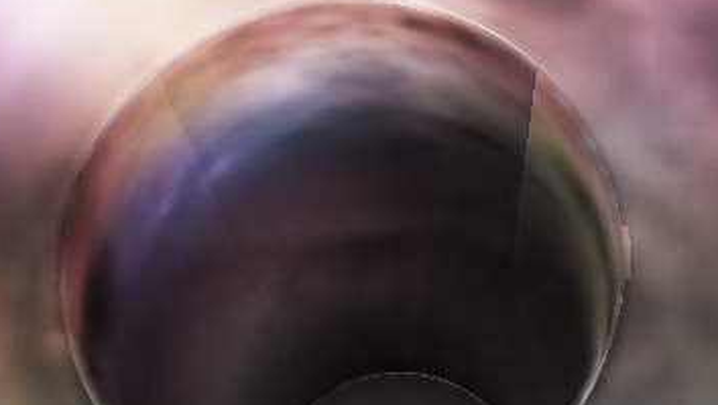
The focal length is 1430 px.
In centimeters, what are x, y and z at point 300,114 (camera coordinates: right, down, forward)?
(-0.5, -0.7, 12.2)

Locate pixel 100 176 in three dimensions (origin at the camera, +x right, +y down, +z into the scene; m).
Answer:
(-0.019, -0.002, 0.105)

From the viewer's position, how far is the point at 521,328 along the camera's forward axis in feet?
0.522

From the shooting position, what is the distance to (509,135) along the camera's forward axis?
0.380 ft

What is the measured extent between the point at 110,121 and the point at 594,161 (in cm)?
3.4

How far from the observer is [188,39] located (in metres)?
0.104

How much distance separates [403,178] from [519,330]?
3.2cm

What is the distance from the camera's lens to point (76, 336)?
101 millimetres

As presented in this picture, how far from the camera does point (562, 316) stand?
0.135 metres

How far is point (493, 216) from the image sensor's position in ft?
0.446

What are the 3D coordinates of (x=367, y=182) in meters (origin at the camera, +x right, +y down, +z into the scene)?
(0.001, -0.002, 0.139)

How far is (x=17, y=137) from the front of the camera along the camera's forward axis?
10.2 cm

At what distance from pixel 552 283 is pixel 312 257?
1.27 inches

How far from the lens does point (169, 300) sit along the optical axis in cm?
13.2

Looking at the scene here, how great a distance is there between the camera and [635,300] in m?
0.095
